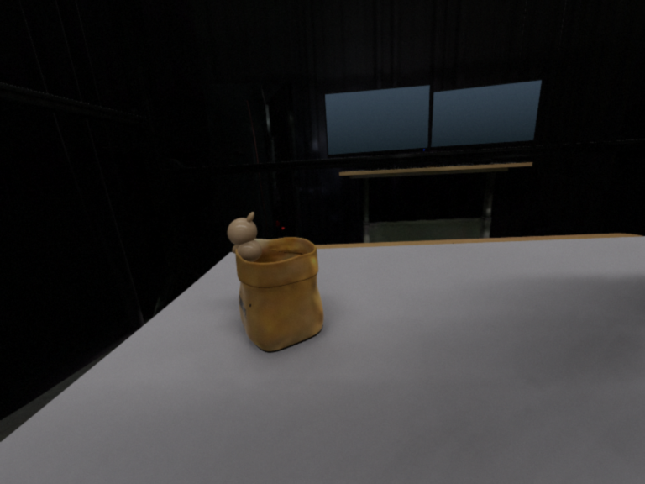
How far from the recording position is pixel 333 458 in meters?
0.136

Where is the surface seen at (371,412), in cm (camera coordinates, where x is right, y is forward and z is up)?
(2.9, 16.1, -10.0)

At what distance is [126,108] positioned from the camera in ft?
4.332

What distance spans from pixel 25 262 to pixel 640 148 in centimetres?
215.2

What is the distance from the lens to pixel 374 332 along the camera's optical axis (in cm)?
23.7

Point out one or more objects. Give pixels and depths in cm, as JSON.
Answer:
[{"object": "yellow holder", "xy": [283, 322], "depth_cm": 21.3}]

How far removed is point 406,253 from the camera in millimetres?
442

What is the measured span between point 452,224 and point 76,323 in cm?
190.0

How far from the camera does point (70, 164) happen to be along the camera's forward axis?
1.018 metres

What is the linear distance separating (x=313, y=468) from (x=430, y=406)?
76mm

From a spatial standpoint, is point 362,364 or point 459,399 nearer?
point 459,399

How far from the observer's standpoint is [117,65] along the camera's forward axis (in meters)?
1.272

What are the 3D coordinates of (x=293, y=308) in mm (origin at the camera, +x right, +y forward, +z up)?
(-23, 215, -53)

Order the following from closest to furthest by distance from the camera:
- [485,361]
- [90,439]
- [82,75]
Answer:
1. [90,439]
2. [485,361]
3. [82,75]

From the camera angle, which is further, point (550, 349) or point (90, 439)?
point (550, 349)

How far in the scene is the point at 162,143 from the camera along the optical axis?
1.196m

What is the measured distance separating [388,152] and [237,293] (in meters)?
1.551

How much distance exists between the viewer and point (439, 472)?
12.8 centimetres
